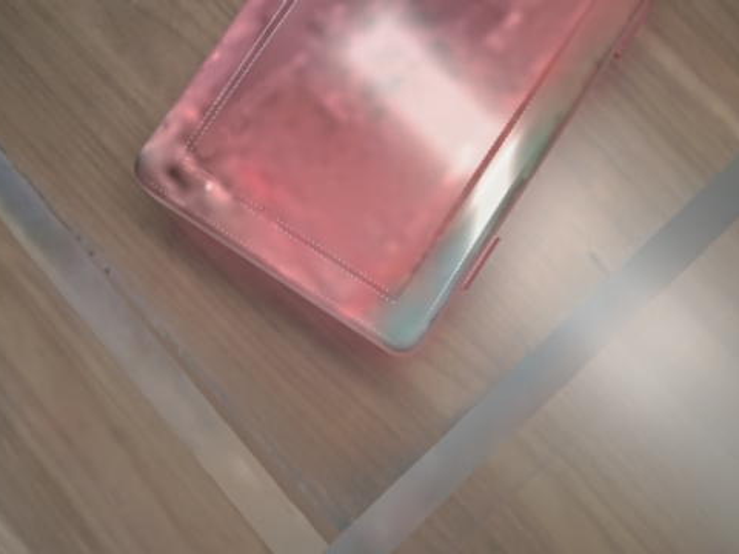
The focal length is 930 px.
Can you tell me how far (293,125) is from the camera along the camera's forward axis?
34.3cm

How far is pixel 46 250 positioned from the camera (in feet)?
1.310

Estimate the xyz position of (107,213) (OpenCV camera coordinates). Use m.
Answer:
(-0.114, -0.028, 0.400)

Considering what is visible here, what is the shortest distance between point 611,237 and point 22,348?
9.95 inches

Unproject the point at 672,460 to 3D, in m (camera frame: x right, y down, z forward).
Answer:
(0.120, 0.073, 0.371)

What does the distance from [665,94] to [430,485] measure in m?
0.191

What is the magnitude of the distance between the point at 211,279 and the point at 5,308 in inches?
3.56

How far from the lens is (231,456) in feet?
1.250

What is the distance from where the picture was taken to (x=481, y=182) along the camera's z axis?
1.096ft

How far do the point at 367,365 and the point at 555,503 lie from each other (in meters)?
0.093

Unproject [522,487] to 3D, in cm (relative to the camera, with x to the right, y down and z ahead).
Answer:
(6.1, 8.4, 37.2)

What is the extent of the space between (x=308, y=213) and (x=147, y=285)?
9.6 cm

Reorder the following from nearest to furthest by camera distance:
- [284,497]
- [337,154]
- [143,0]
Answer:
1. [337,154]
2. [284,497]
3. [143,0]

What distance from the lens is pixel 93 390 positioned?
1.275 ft

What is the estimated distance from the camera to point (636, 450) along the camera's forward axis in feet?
1.221

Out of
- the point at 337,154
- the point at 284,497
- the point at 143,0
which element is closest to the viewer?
the point at 337,154

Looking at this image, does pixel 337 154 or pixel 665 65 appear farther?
pixel 665 65

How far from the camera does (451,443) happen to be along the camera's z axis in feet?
1.235

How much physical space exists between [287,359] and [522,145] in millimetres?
131

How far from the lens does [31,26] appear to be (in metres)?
0.416

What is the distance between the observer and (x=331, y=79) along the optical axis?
34.5 centimetres

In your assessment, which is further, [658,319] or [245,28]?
[658,319]

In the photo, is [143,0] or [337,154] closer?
[337,154]
